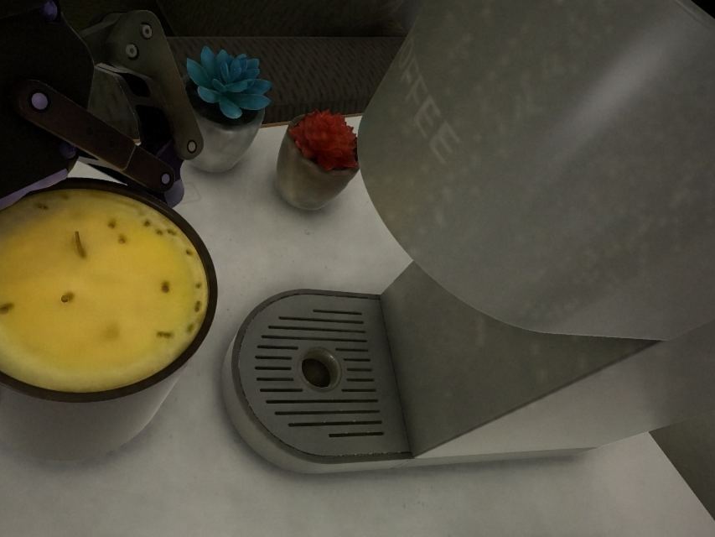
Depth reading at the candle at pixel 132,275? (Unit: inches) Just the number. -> 7.6
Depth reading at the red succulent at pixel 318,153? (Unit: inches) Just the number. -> 14.4
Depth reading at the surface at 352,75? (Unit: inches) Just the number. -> 24.5
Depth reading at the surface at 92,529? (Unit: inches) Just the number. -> 9.5
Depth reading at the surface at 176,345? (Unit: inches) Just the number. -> 7.3
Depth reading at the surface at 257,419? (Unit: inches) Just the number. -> 10.7
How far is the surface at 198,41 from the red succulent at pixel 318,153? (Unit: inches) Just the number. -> 10.7
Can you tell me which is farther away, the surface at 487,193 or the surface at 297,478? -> surface at 297,478
